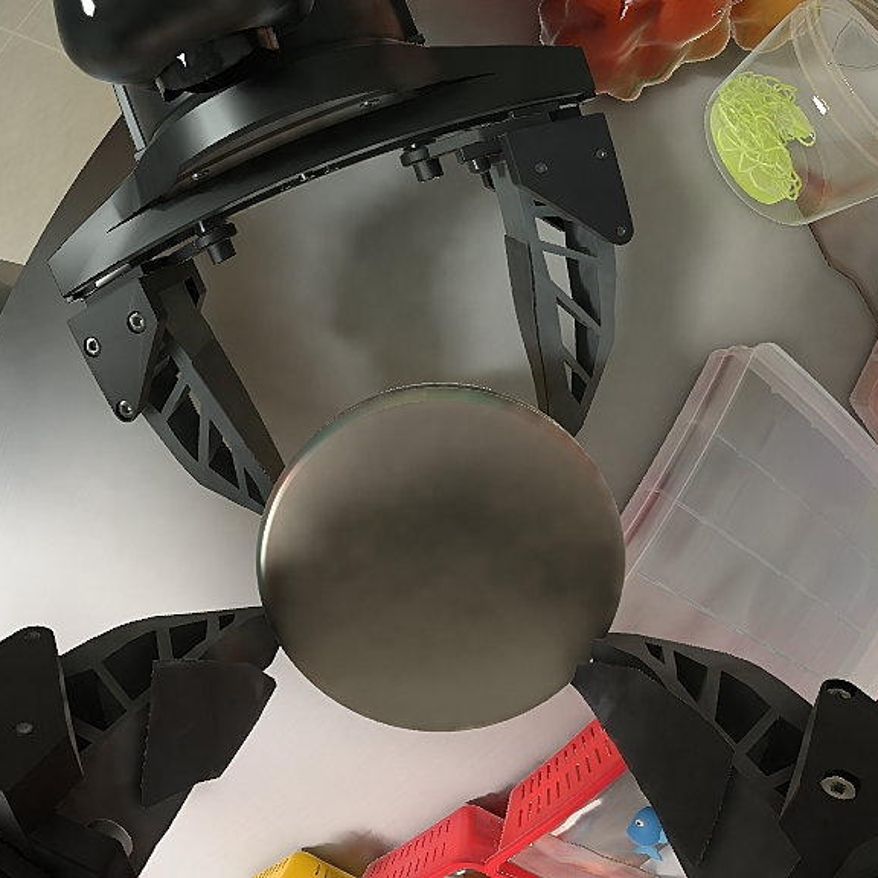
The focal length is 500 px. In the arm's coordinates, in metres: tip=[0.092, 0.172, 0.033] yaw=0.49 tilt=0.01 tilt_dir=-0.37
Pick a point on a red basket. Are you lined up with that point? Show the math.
Red basket: pixel (598, 781)
Where the gripper would land: (437, 569)
Offset right in the picture ≈ 0.072 m
Offset up in the picture ≈ -0.087 m
Picture right, in the arm's axes = (cos(yaw), sin(yaw)) = (cos(0.49), sin(0.49)) = (0.882, 0.471)
Picture up, in the arm's axes = (-sin(yaw), cos(yaw)) = (-0.471, 0.882)
Move = offset right × picture right + offset up × picture up = 0.072 × (0.882, 0.471) + (-0.087) × (-0.471, 0.882) = (0.104, -0.043) m
Goal = tip + move = (0.092, 0.172) + (0.104, -0.043) = (0.196, 0.129) m
Distance to move = √(0.104² + (-0.043)²) = 0.113 m
Lined up (within 0.02 m)? 0.113 ≥ 0.02, so no
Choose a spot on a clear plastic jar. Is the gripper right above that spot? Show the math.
Clear plastic jar: pixel (794, 163)
Where the gripper would land: (437, 569)
Offset right in the picture ≈ 0.133 m
Offset up in the picture ≈ 0.164 m
Picture right, in the arm's axes = (cos(yaw), sin(yaw)) = (cos(0.49), sin(0.49)) = (0.882, 0.471)
Picture up, in the arm's axes = (-sin(yaw), cos(yaw)) = (-0.471, 0.882)
Move = offset right × picture right + offset up × picture up = 0.133 × (0.882, 0.471) + 0.164 × (-0.471, 0.882) = (0.040, 0.207) m
Goal = tip + move = (0.092, 0.172) + (0.040, 0.207) = (0.132, 0.379) m
Distance to move = √(0.040² + 0.207²) = 0.211 m
Lined up (within 0.02 m)? 0.211 ≥ 0.02, so no
